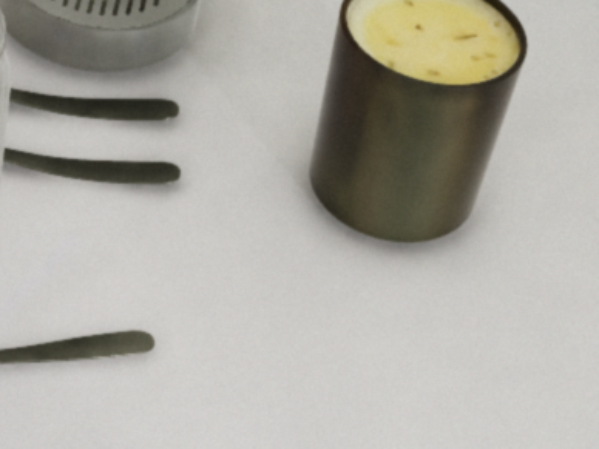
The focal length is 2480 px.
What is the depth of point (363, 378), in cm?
112.0
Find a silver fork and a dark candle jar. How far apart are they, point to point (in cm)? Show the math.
Silver fork: at (57, 168), depth ≈ 119.8 cm
Dark candle jar: at (423, 107), depth ≈ 113.0 cm
Offset in the image plane ≈ 17.0 cm
Depth offset = 119.8 − 113.0 = 6.8 cm
Straight-line distance = √(offset in the image plane² + depth offset²) = √(17.0² + 6.8²) = 18.3 cm
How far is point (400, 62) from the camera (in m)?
1.142
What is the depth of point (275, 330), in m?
1.136
